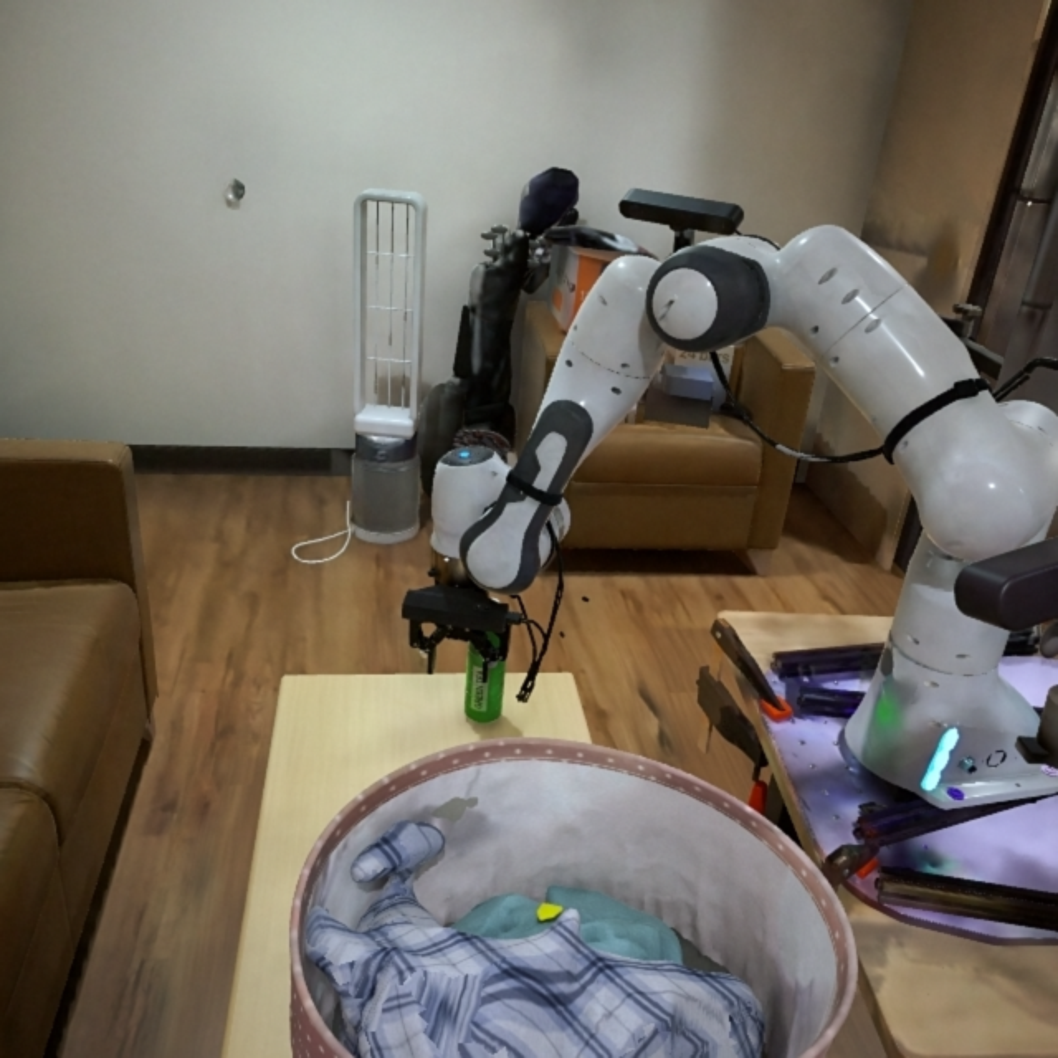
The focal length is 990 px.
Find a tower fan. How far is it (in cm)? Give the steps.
Pixel: (384, 433)
Edges: (387, 543), (391, 190)
Span in the image = sqrt((391 - 387)^2 + (543 - 190)^2) = 353 px
Physical span: about 102.3 cm
Distance = focal length * physical span / span in the image = 990 * 102.3 / 353 = 286.9 cm
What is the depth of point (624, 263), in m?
1.057
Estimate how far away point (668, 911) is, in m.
0.893
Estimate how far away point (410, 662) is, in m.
2.492
